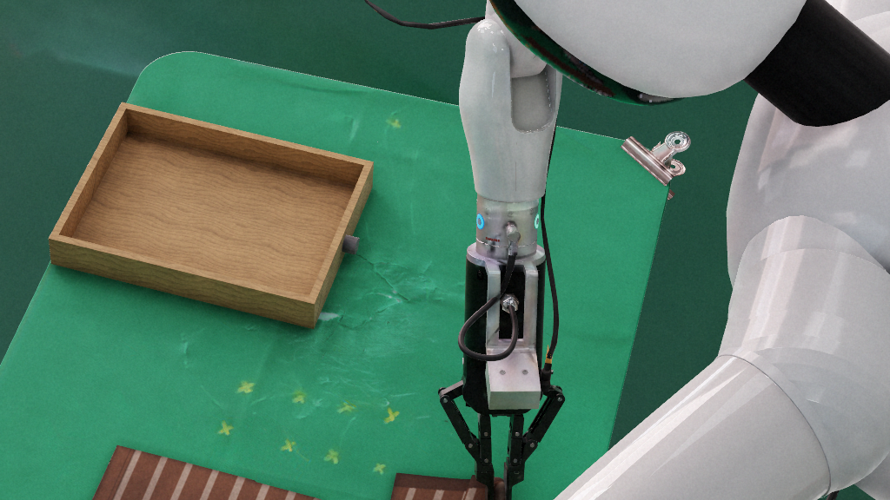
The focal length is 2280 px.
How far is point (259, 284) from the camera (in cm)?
227.9
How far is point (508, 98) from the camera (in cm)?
197.7
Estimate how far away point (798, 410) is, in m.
1.388
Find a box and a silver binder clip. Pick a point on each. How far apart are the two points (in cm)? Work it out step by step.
Box: at (222, 207), depth ≈ 239.4 cm
Silver binder clip: at (654, 162), depth ≈ 247.1 cm
Offset across the image ≈ 46.3 cm
Depth offset = 247.1 - 239.4 = 7.7 cm
Distance = sqrt(offset across the image^2 + depth offset^2) = sqrt(46.3^2 + 7.7^2) = 46.9 cm
